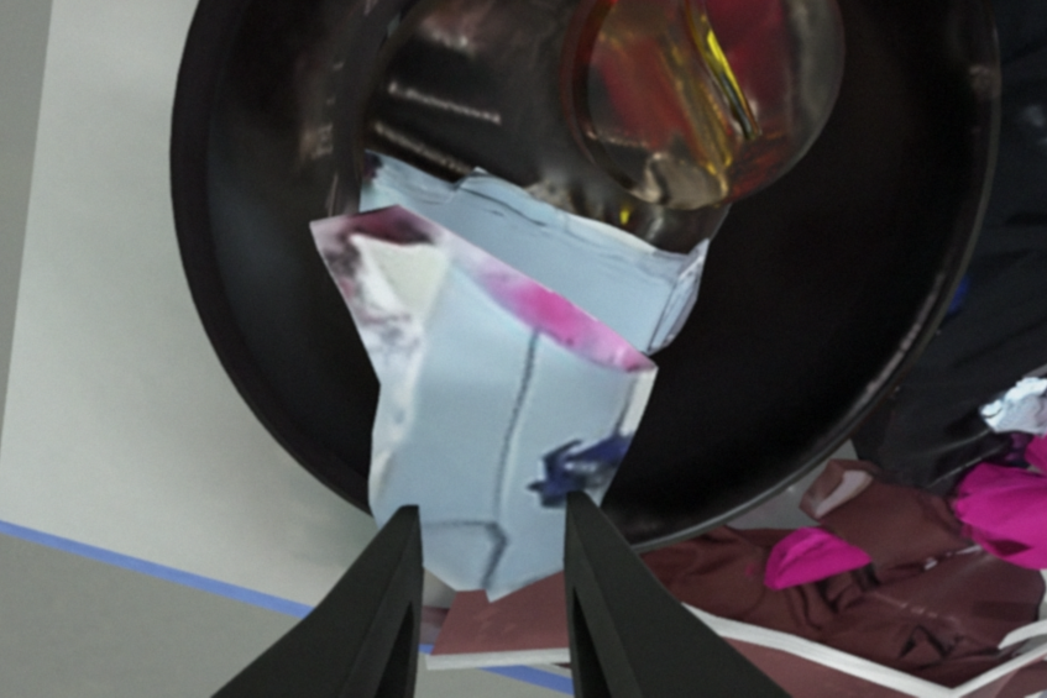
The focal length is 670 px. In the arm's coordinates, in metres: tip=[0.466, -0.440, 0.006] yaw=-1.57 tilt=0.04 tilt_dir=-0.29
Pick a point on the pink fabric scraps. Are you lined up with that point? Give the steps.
Pink fabric scraps: at (995, 504)
Where the gripper would land: (491, 306)
Gap right in the picture ≈ 0.191 m
Gap up in the picture ≈ -0.095 m
Picture right, in the arm's axes = (cos(yaw), sin(yaw)) = (cos(-1.57), sin(-1.57)) = (0.001, -1.000)
Picture up, in the arm's axes = (-sin(yaw), cos(yaw)) = (1.000, 0.001)
Move = gap right · picture right + gap up · picture up = 0.191 · (0.001, -1.000) + (-0.095) · (1.000, 0.001) = (-0.095, -0.191) m
New position = tip + move = (0.466, -0.440) + (-0.095, -0.191) = (0.371, -0.631) m
Length of the move = √((-0.095)² + (-0.191)²) = 0.213 m
Lined up (within 0.02 m)? 0.213 ≥ 0.02, so no
